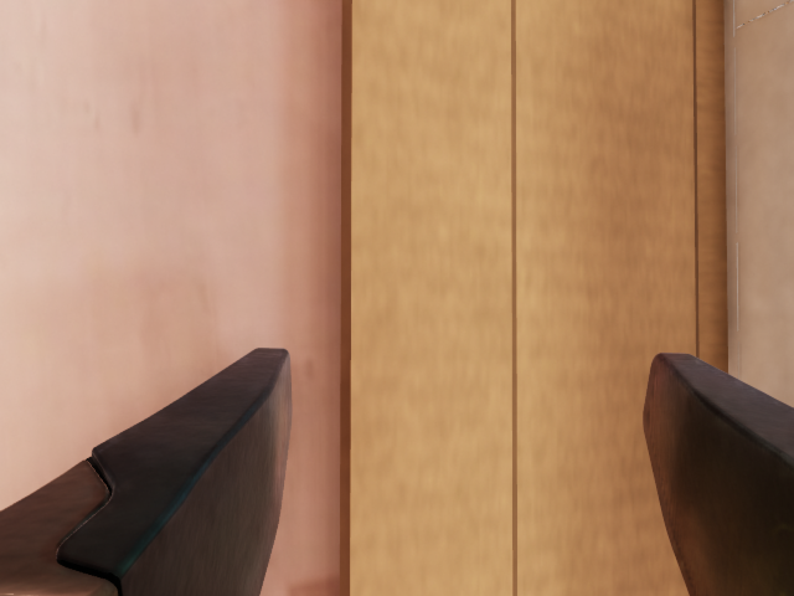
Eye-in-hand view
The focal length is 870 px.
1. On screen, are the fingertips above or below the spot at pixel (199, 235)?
Below.
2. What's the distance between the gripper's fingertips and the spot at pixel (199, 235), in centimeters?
5.4
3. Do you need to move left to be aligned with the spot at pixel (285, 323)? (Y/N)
Y.
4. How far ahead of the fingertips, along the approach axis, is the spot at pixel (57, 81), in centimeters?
3.9
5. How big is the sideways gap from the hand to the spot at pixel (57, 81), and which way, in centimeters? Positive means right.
-6.1
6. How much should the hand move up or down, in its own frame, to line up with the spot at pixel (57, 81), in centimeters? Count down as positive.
-3.1
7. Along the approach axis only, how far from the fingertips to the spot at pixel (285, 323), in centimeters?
3.2
